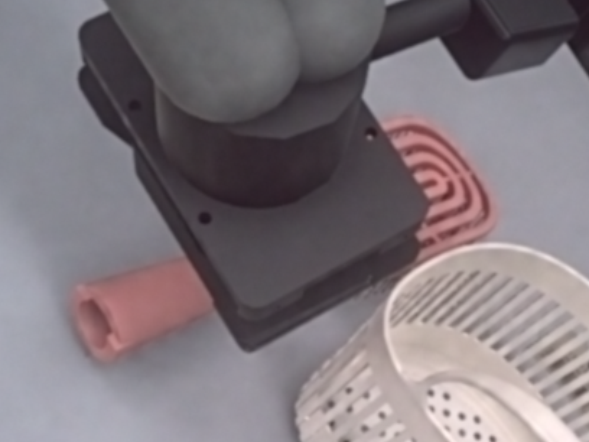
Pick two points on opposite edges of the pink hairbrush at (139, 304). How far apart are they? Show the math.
Physical size: about 3.0 cm
Endpoints: (124, 271), (156, 339)
Apparent size = sqrt((156 - 124)^2 + (339 - 271)^2) = 75 px
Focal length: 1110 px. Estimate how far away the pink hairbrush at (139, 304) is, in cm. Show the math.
Distance = focal length * physical size / apparent size = 1110 * 3.0 / 75 = 44.4 cm
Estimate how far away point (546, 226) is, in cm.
60.9
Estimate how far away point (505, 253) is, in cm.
45.1
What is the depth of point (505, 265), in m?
0.460
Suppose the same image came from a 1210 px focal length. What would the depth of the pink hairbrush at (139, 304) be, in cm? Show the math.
Distance = focal length * physical size / apparent size = 1210 * 3.0 / 75 = 48.4 cm
